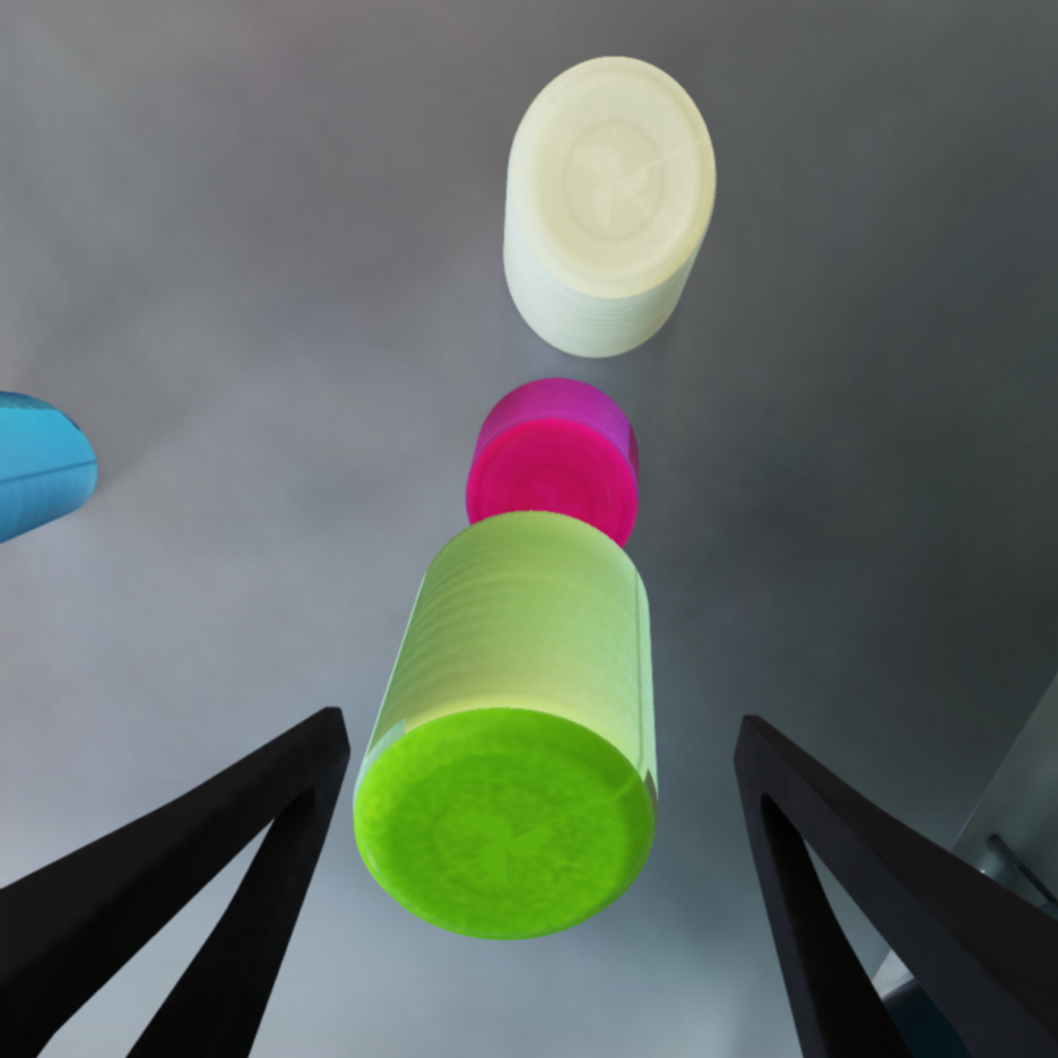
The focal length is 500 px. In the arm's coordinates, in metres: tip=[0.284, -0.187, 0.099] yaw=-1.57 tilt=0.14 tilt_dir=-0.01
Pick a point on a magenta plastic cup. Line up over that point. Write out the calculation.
Magenta plastic cup: pixel (541, 424)
Spot straight below the gripper: (557, 550)
Offset right in the image ≈ -0.005 m
Offset up in the image ≈ 0.059 m
Image right, in the arm's axes = (cos(yaw), sin(yaw)) = (cos(-1.57), sin(-1.57)) = (0.001, -1.000)
Image up, in the arm's axes = (-sin(yaw), cos(yaw)) = (1.000, 0.001)
Move = offset right * image right + offset up * image up = -0.005 * (0.001, -1.000) + 0.059 * (1.000, 0.001) = (0.059, 0.005) m
Goal = tip + move = (0.284, -0.187) + (0.059, 0.005) = (0.343, -0.182) m
Length of the move = sqrt(0.059^2 + 0.005^2) = 0.059 m
Lined up already (within 0.02 m)? 0.059 >= 0.02, so no
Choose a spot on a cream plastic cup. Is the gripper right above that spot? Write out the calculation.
Cream plastic cup: pixel (618, 198)
Spot straight below the gripper: (557, 550)
Offset right in the image ≈ 0.014 m
Offset up in the image ≈ 0.115 m
Image right, in the arm's axes = (cos(yaw), sin(yaw)) = (cos(-1.57), sin(-1.57)) = (0.001, -1.000)
Image up, in the arm's axes = (-sin(yaw), cos(yaw)) = (1.000, 0.001)
Move = offset right * image right + offset up * image up = 0.014 * (0.001, -1.000) + 0.115 * (1.000, 0.001) = (0.115, -0.014) m
Goal = tip + move = (0.284, -0.187) + (0.115, -0.014) = (0.399, -0.201) m
Length of the move = sqrt(0.115^2 + (-0.014)^2) = 0.116 m
Lined up (within 0.02 m)? 0.116 >= 0.02, so no
